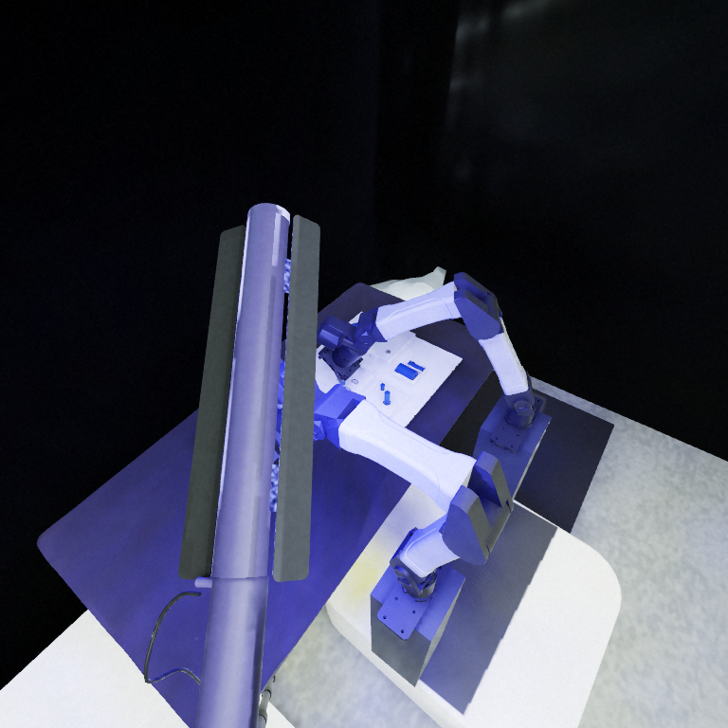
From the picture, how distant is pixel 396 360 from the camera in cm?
132.7

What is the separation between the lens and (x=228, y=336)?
1.444 feet

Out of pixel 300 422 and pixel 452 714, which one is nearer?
pixel 300 422

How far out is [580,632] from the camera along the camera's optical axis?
4.076 ft

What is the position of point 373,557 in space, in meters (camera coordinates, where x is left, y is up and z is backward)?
(-0.032, -0.614, -1.397)

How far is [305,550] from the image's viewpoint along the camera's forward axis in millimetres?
371

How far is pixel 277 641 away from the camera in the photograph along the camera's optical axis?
823 millimetres

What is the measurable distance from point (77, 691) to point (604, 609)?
53.51 inches

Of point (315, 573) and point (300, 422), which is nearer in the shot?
point (300, 422)

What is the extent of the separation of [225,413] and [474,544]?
349 mm

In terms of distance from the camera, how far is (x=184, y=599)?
0.876 metres

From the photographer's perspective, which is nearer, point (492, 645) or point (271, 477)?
point (271, 477)

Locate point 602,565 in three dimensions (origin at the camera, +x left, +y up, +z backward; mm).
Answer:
(-739, -625, -1369)

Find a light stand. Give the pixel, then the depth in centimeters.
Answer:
(241, 442), 36.9 centimeters

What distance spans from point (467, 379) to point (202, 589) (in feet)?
2.761

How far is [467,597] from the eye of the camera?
131.1 cm

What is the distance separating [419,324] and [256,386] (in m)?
0.611

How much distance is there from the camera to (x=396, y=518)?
58.58 inches
